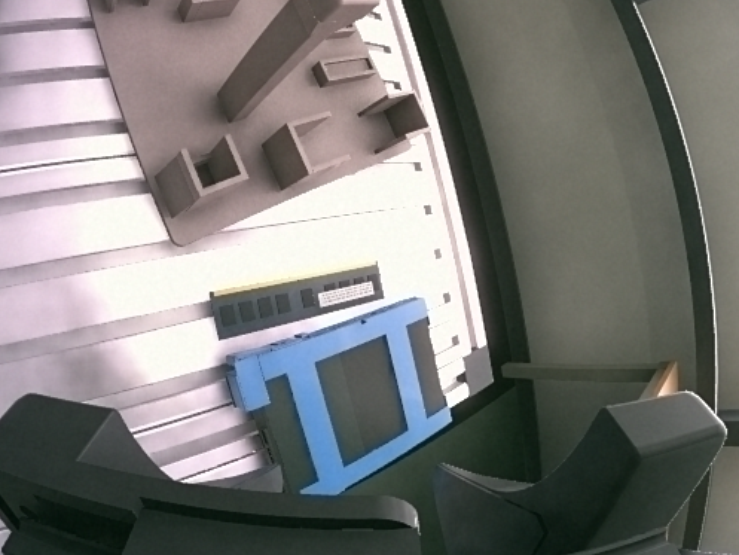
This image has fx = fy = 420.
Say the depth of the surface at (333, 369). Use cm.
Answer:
About 26.7 cm from the camera.
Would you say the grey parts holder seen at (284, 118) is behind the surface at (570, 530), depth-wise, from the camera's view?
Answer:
yes
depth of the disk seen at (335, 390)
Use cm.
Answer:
That's 26.6 cm.
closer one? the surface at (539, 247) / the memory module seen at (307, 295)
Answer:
It looks like the memory module seen at (307, 295) is nearer.
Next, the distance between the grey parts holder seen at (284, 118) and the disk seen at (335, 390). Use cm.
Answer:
Around 19.0 cm.
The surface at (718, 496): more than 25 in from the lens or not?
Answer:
yes
